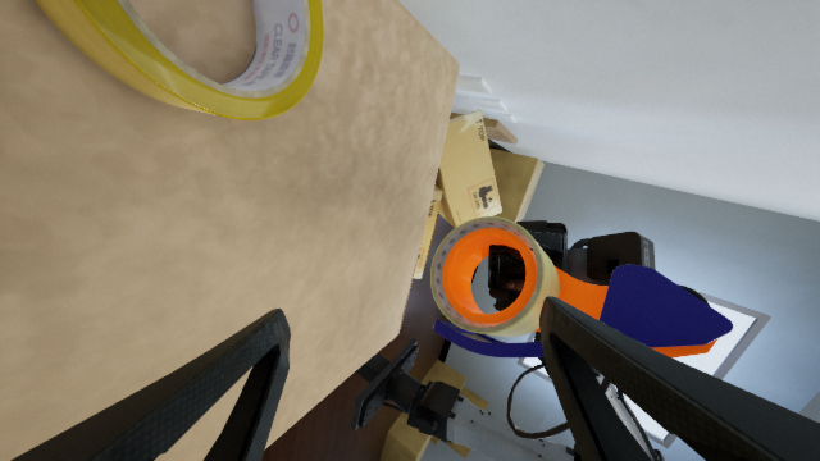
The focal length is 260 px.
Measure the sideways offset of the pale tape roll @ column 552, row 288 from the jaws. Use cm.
Roughly 10 cm right.
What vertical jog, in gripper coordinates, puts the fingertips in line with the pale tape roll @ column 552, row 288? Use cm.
For the arm to point straight at the pale tape roll @ column 552, row 288, its up/down shift in the end effector's frame is 5 cm down.
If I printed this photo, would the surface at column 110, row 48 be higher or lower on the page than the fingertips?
The surface at column 110, row 48 is higher in the photo.
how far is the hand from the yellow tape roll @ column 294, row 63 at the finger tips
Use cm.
Approximately 15 cm.
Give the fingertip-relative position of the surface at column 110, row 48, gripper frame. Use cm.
Approximately 11 cm left, 9 cm up and 4 cm forward.
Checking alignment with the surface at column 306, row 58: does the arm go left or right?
Pretty sure it's left.
